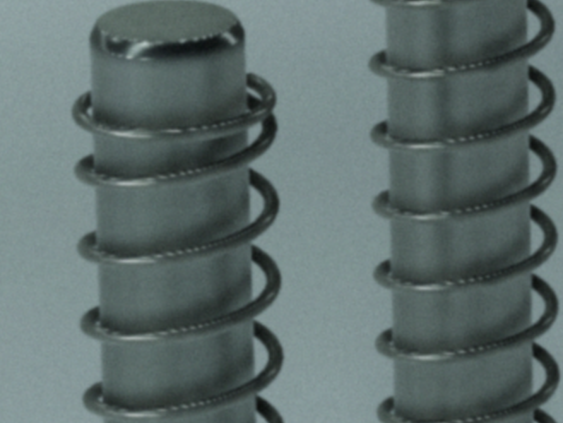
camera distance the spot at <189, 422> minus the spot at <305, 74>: -17.5 centimetres
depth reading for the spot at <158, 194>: 53.2 centimetres
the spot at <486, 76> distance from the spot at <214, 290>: 5.5 centimetres
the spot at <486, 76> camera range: 58.3 centimetres
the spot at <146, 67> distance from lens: 52.9 centimetres
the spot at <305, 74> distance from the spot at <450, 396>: 12.5 centimetres
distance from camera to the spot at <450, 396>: 59.2 centimetres
